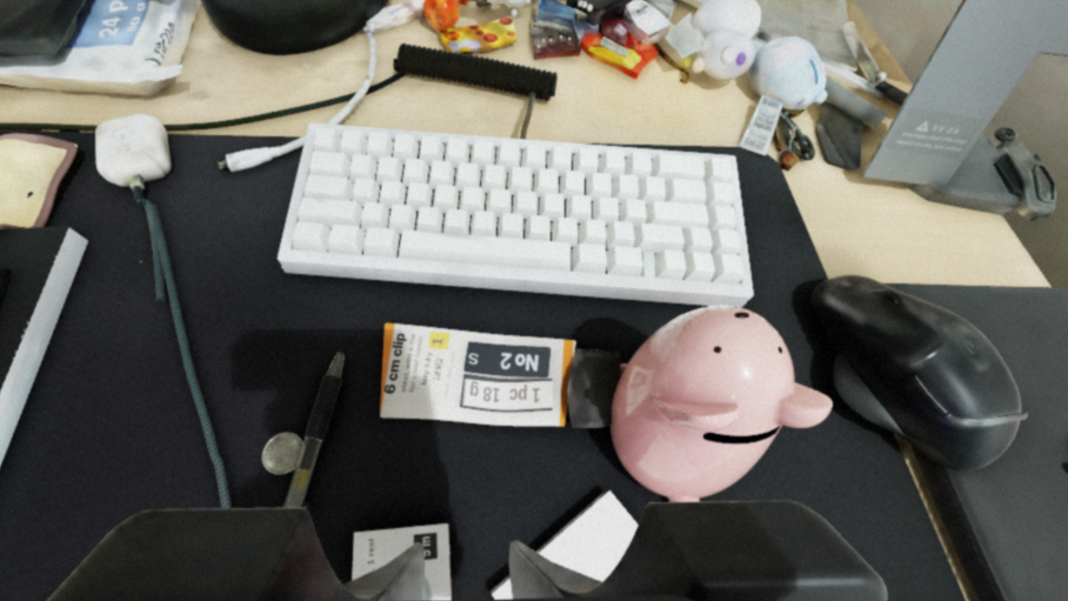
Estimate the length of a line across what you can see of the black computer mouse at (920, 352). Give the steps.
Actual size ≈ 7.9 cm
Opposite edges: (876, 425), (947, 309)
Size in the image = √((947 − 876)² + (425 − 309)²) = 136 px
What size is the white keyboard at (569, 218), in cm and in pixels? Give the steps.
Actual size ≈ 31.4 cm
Opposite edges: (291, 197), (745, 232)
Size in the image = √((745 − 291)² + (232 − 197)²) = 455 px
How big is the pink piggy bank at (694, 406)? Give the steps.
Actual size ≈ 9.9 cm
Opposite edges: (620, 459), (785, 343)
Size in the image = √((785 − 620)² + (459 − 343)²) = 202 px
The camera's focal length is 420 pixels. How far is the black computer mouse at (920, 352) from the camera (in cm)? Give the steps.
Distance = focal length × actual size / size in the image = 420 × 7.9 / 136 = 24.4 cm
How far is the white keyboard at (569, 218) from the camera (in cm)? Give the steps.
Distance = focal length × actual size / size in the image = 420 × 31.4 / 455 = 29.0 cm
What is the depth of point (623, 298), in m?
0.294
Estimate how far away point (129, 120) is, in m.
0.326
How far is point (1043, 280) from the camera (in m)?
0.325
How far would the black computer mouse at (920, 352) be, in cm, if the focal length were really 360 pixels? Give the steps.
Distance = focal length × actual size / size in the image = 360 × 7.9 / 136 = 20.9 cm
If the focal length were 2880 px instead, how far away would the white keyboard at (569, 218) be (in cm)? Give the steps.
Distance = focal length × actual size / size in the image = 2880 × 31.4 / 455 = 198.8 cm
